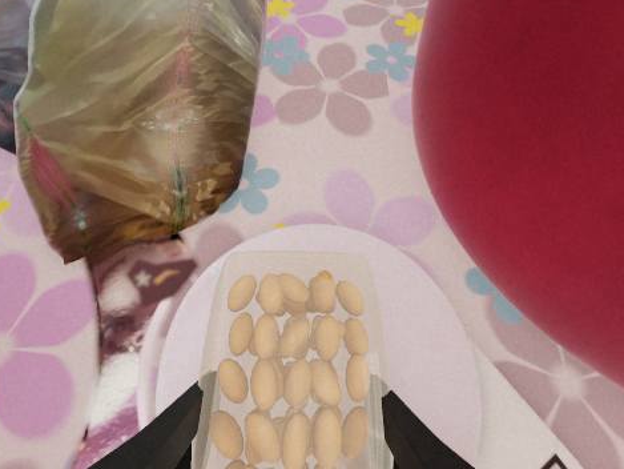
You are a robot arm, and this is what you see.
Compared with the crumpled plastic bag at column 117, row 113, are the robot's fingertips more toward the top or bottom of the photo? The robot's fingertips are closer to the bottom edge than the crumpled plastic bag at column 117, row 113.
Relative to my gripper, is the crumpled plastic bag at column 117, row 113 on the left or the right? I'm going with left.
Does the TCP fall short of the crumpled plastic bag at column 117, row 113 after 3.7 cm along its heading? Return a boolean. true
